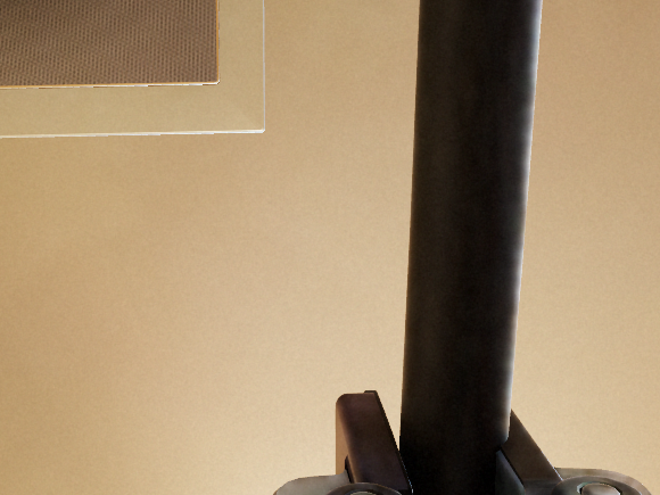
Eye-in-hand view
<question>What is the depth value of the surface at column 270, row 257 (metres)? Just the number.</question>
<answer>0.483</answer>
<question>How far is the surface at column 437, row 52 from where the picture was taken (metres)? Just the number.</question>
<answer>0.134</answer>
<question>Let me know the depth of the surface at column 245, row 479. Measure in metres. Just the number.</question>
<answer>0.509</answer>
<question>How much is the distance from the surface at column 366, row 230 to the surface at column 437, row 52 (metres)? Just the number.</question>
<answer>0.352</answer>
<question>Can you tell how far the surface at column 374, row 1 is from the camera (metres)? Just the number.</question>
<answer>0.462</answer>
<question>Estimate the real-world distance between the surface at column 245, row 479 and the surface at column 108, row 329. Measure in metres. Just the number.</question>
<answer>0.108</answer>
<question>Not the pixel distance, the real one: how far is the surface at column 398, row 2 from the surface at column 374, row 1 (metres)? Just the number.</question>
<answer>0.011</answer>
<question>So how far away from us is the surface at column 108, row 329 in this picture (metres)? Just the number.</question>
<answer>0.480</answer>
